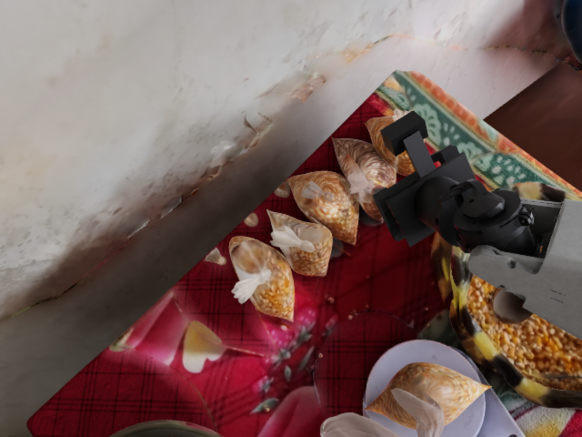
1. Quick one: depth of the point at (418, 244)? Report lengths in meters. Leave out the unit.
0.802
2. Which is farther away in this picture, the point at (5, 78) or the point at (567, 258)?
point at (5, 78)
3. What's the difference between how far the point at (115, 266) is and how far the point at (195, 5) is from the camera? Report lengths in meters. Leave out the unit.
0.360
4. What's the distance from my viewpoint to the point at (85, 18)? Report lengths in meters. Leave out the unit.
0.609
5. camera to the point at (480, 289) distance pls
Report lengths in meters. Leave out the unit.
0.727
